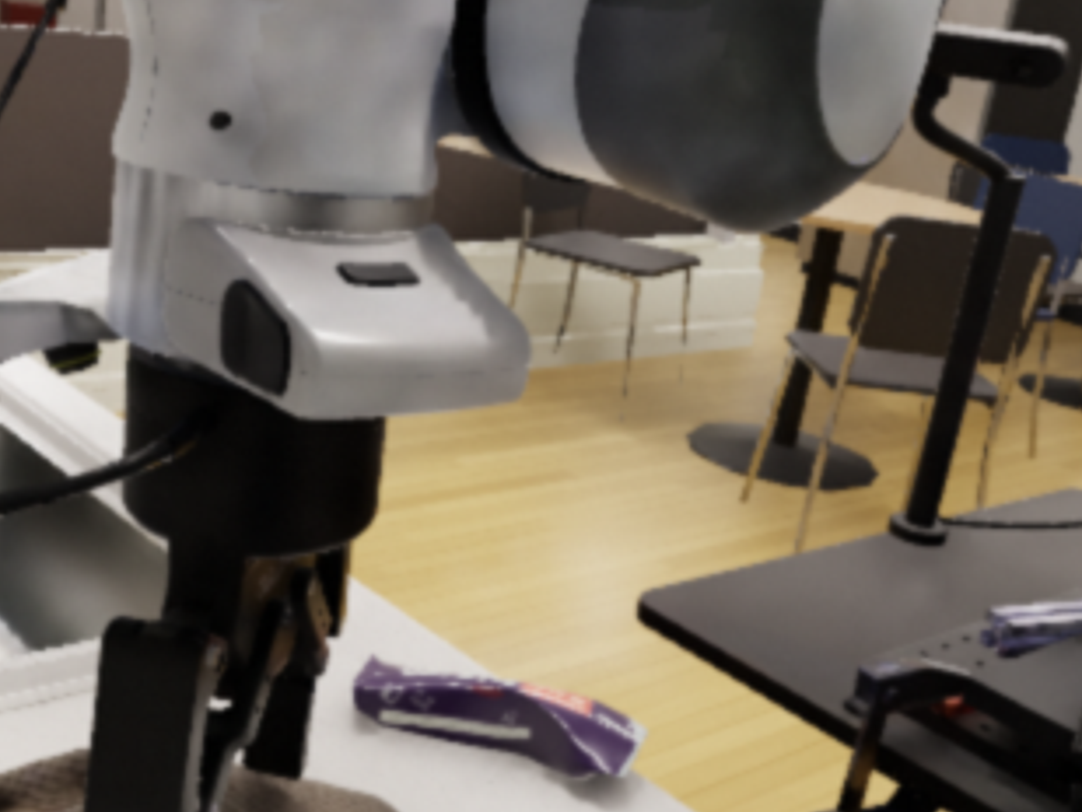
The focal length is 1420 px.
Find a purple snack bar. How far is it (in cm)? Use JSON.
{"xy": [418, 705], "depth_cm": 68.4}
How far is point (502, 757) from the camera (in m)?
0.68
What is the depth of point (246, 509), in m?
0.38
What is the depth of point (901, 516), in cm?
117.9
